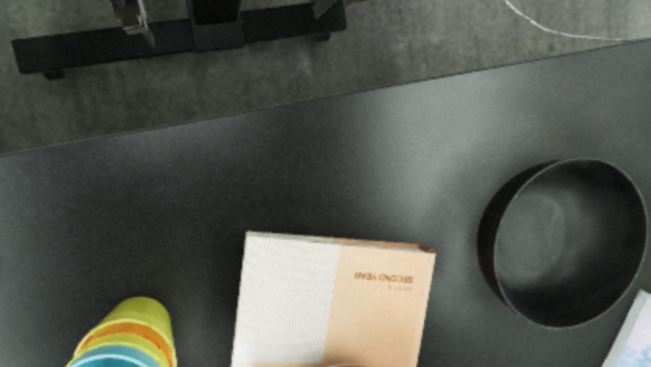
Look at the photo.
Edge to edge, how wide is the empty black bowl @ column 530, row 241? Round it. Answer: About 0.18 metres.
Next, the distance between the empty black bowl @ column 530, row 241 and the yellow cup @ column 109, row 339. Round it. Answer: About 0.43 metres.
